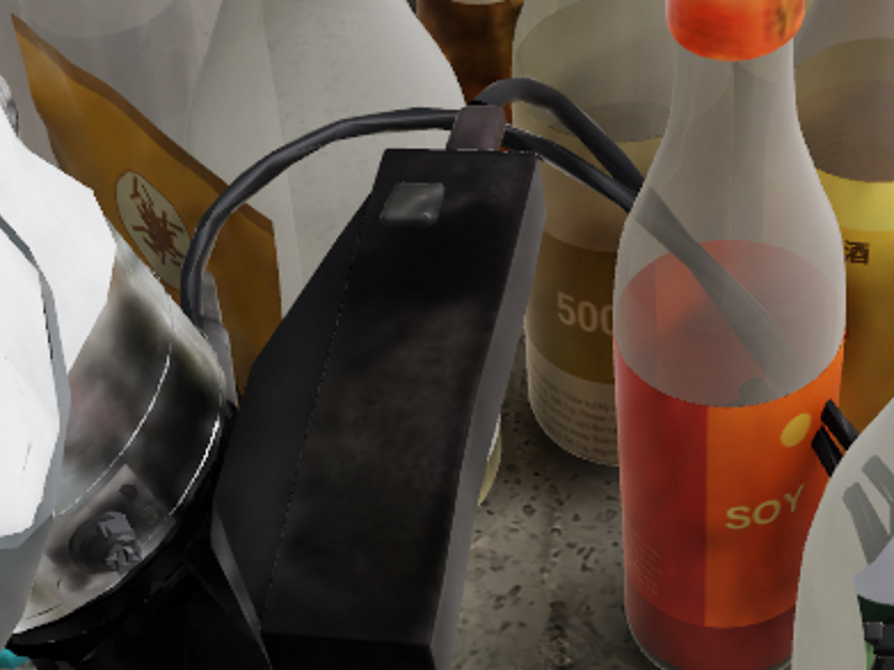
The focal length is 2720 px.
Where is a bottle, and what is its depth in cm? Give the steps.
Pixel: (723, 161)
Edge pixels: (615, 362), (840, 362)
Apparent span = 840 − 615 = 225 px
True span ≈ 5.6 cm
Distance from the camera = focal length × true span / apparent span = 2720 × 5.6 / 225 = 67.7 cm
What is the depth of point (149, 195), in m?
0.733
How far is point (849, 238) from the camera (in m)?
0.702
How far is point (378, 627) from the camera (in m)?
0.522
